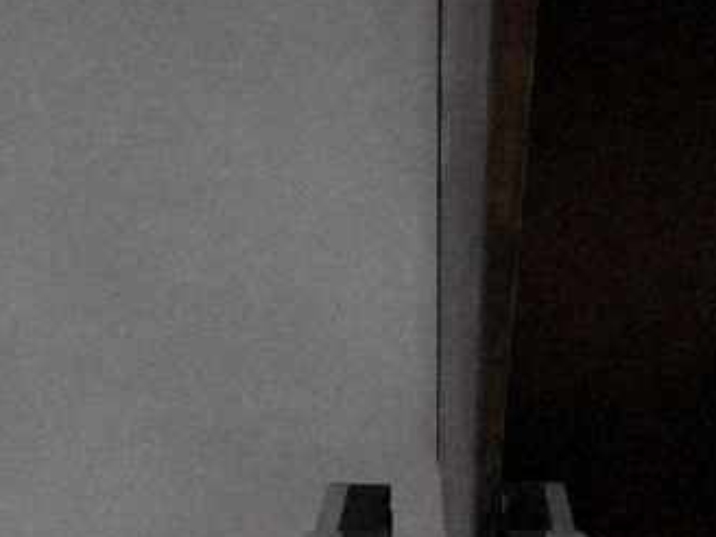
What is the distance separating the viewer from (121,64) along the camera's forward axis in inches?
9.17

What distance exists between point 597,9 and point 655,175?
65 millimetres

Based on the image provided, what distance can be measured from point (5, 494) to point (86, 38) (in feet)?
0.90

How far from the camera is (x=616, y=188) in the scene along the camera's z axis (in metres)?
0.23

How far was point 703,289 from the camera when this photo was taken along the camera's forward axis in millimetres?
243

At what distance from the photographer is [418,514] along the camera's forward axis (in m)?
0.35

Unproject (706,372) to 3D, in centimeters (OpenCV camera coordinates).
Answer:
(17.1, 5.1, 26.6)

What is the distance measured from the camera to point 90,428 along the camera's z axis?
33.4 cm

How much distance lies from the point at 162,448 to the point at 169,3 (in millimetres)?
223

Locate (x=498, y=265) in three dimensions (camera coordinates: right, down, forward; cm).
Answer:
(2.0, 0.0, 8.1)

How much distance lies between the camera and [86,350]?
0.30m

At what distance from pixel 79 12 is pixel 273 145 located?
0.07 m

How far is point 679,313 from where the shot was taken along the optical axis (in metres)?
0.25

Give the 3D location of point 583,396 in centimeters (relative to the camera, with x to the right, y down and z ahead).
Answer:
(11.5, 6.4, 28.1)

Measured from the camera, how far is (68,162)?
255mm

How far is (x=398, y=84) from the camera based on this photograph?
0.729 feet

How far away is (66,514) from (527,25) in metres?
0.40
